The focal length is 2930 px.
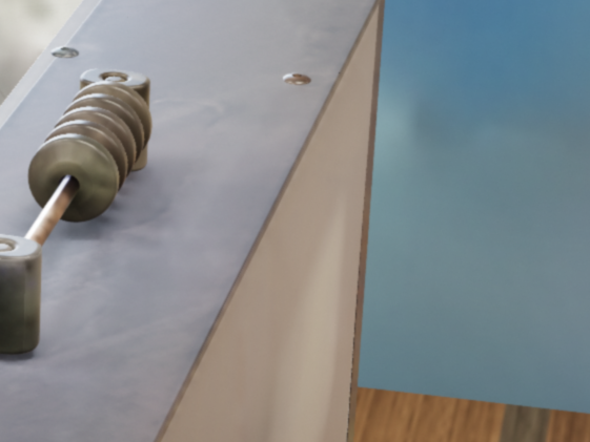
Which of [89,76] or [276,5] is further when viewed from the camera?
[276,5]

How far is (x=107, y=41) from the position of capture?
1176mm

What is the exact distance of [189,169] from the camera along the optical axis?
3.458 ft

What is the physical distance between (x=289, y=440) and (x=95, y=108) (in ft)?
0.718

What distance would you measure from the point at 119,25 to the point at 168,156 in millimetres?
145

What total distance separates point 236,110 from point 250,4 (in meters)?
0.127

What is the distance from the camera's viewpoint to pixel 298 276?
3.718 ft

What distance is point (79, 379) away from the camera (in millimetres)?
891

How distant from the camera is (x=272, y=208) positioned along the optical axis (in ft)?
3.365

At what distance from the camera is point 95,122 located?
1.002 metres

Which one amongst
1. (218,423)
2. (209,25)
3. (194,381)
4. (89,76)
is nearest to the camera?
(194,381)

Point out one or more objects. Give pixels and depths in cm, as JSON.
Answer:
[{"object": "score bead", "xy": [44, 164], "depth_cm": 98.1}]

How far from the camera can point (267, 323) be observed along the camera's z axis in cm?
106.4

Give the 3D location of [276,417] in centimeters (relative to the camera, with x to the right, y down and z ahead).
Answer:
(-0.7, 7.5, 112.2)

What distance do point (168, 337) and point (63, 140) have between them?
93mm

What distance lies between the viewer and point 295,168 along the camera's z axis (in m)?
1.065

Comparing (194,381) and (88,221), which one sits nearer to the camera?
(194,381)

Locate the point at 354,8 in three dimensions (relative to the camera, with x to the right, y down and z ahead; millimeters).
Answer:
(25, -89, 1232)
